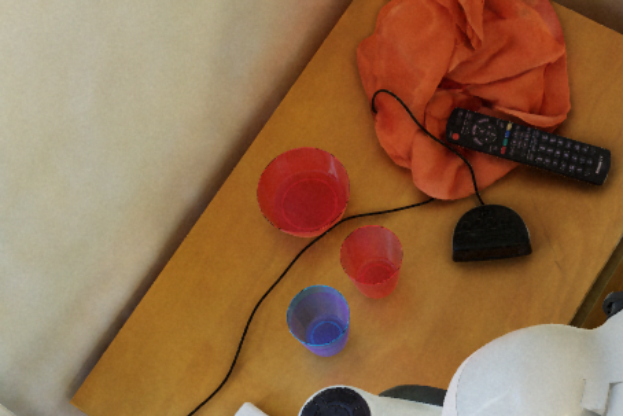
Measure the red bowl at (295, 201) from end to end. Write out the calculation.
Real span ≈ 11.8 cm
Opposite edges: (261, 176), (346, 205)
Span in pixels = √((346 - 261)² + (205 - 176)²) = 90 px
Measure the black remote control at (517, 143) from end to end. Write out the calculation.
Real span ≈ 21.4 cm
Opposite edges: (447, 123), (609, 169)
Span in pixels = √((609 - 447)² + (169 - 123)²) = 168 px
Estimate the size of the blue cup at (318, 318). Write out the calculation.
Real span ≈ 8.6 cm
Opposite edges: (318, 285), (318, 355)
Span in pixels = 355 - 285 = 70 px
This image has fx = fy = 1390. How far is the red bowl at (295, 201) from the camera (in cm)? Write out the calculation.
Depth = focal length · real span / span in pixels = 1390 · 11.8 / 90 = 182.2 cm
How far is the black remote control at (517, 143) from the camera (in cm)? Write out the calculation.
Depth = focal length · real span / span in pixels = 1390 · 21.4 / 168 = 177.1 cm
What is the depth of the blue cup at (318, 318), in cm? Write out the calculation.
Depth = focal length · real span / span in pixels = 1390 · 8.6 / 70 = 170.8 cm
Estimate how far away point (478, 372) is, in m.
1.048
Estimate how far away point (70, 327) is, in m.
1.693
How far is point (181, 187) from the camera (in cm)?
178.5
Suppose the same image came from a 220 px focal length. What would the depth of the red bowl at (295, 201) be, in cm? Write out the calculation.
Depth = focal length · real span / span in pixels = 220 · 11.8 / 90 = 28.8 cm
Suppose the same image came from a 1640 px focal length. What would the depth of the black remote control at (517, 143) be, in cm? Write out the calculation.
Depth = focal length · real span / span in pixels = 1640 · 21.4 / 168 = 208.9 cm
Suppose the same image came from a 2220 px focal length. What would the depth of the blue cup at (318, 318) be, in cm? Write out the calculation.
Depth = focal length · real span / span in pixels = 2220 · 8.6 / 70 = 272.7 cm
